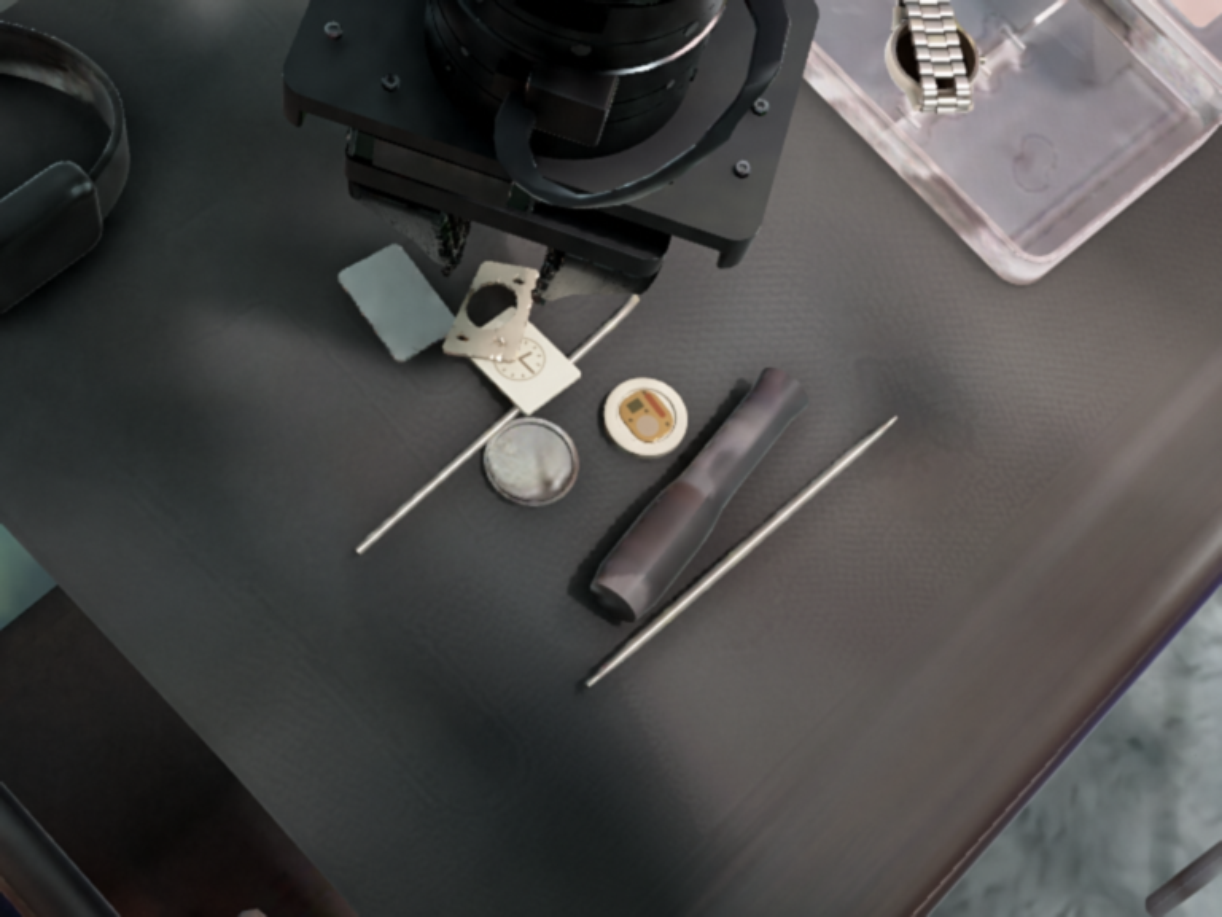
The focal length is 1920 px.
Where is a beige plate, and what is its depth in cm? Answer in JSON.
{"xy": [474, 335], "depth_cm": 49.9}
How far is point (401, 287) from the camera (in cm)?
50.3
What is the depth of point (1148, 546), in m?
0.50
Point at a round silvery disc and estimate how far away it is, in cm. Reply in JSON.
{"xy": [524, 473], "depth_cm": 49.0}
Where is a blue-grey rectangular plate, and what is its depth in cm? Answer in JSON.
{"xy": [400, 320], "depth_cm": 49.9}
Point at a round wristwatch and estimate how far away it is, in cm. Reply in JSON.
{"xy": [915, 58], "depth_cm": 54.9}
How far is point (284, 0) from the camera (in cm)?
53.4
